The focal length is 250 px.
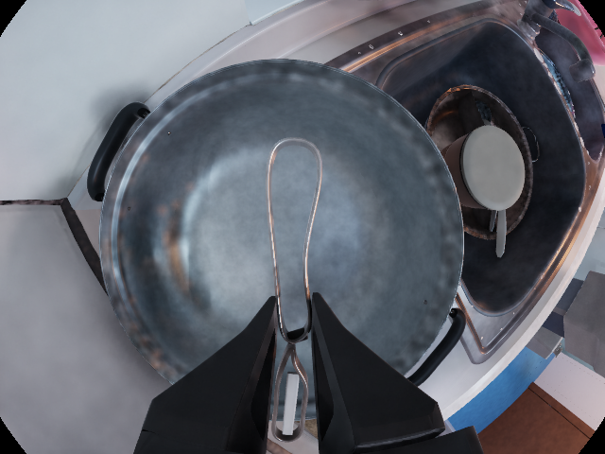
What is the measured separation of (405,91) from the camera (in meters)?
0.383

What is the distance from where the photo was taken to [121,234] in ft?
0.523

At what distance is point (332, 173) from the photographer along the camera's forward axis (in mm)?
230

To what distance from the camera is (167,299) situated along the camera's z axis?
20.0cm

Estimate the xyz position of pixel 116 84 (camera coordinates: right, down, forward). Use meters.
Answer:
(-0.142, -0.108, 0.127)

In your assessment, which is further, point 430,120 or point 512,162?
point 430,120

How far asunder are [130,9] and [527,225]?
63.9 cm

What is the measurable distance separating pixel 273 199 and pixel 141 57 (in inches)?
6.80

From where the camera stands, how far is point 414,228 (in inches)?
7.64

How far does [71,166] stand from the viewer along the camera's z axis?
0.151 metres

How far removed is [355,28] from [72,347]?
0.412 m

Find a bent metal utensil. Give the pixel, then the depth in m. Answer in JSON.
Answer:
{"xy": [299, 334], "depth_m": 0.106}

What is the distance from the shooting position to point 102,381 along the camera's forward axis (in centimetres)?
11.4

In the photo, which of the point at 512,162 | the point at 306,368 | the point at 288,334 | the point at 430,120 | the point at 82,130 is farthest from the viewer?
the point at 430,120

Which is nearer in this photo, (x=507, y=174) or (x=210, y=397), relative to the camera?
(x=210, y=397)

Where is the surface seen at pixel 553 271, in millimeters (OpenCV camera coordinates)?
(418, 75, 252)

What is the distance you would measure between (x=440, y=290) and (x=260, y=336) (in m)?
0.153

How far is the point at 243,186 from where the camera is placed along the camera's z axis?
0.229 meters
